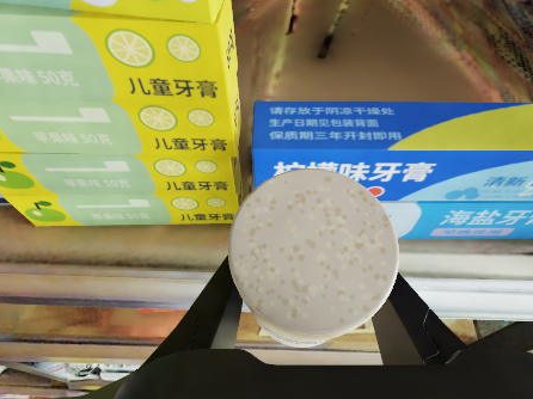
With respect to the fingers, the light blue toothpaste box seen at 492,222 is located on the right.
The lateral correction needed for the yellow green toothpaste box seen at 62,129 is to the left.
Ignoring sideways offset, the light blue toothpaste box seen at 492,222 is ahead of the fingertips along the gripper's axis by 0.08 m.
The approach-axis offset between the TCP and the yellow green toothpaste box seen at 62,129 is 0.06 m.
